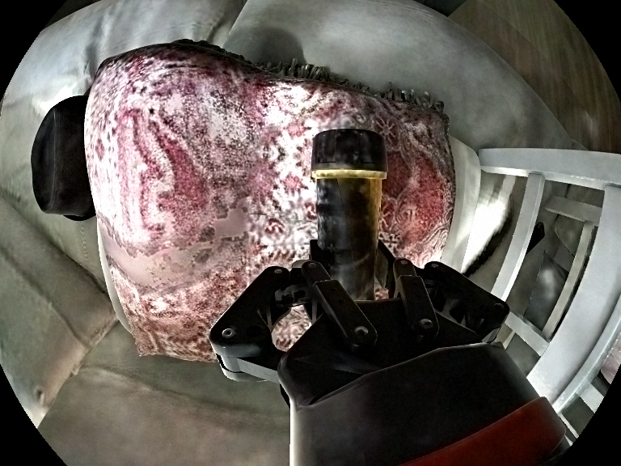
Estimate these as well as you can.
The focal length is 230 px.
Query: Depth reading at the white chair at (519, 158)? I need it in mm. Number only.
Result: 195
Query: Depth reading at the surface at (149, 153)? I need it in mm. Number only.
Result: 131
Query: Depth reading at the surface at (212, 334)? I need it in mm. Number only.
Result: 76
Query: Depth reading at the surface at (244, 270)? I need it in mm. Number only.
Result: 222
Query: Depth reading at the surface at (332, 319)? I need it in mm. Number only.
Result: 83
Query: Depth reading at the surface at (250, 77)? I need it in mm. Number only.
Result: 167
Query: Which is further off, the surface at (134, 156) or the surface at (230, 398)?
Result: surface at (230, 398)
